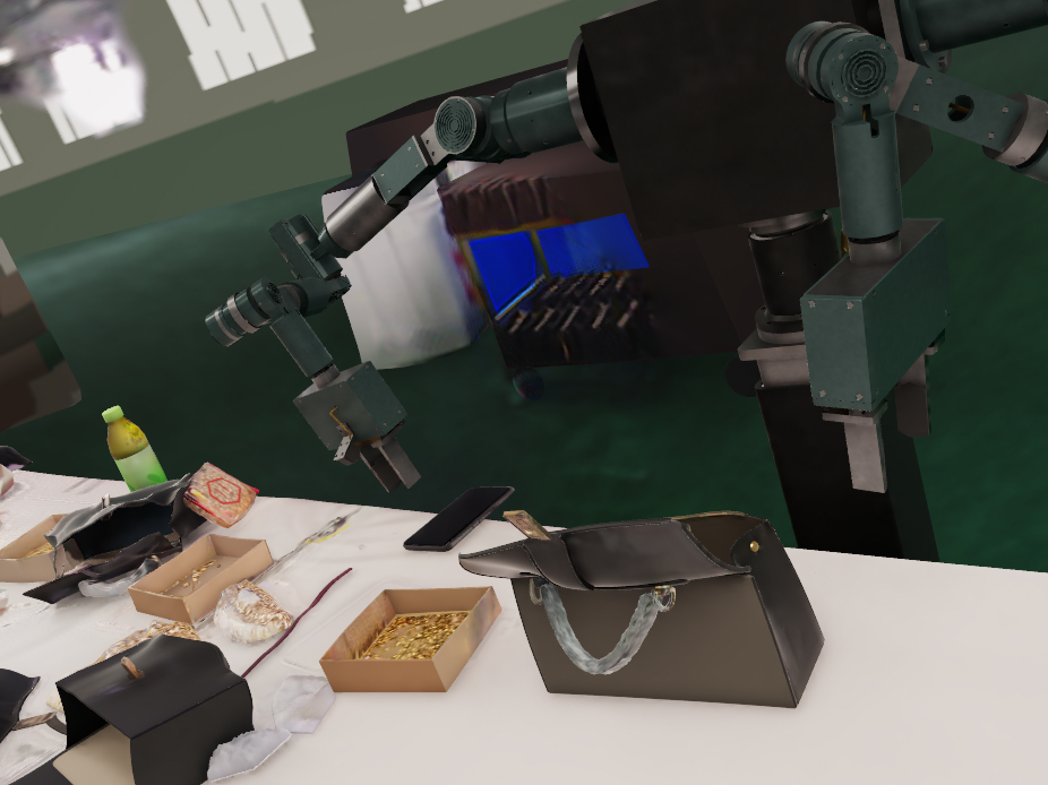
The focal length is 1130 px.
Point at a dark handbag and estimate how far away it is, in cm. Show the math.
Pixel: (576, 600)
Edge pixels: (513, 594), (814, 613)
Size in the image = √((814 − 513)² + (613 − 594)²) = 302 px
Real size ≈ 26.5 cm
Depth = focal length × real size ÷ size in the image = 1130 × 26.5 ÷ 302 = 99.2 cm
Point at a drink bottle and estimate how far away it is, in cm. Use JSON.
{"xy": [131, 458], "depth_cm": 185.1}
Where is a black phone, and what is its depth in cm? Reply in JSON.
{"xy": [456, 519], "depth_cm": 149.4}
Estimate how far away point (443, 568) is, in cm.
140.5
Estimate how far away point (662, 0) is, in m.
1.243
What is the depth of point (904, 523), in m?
1.452
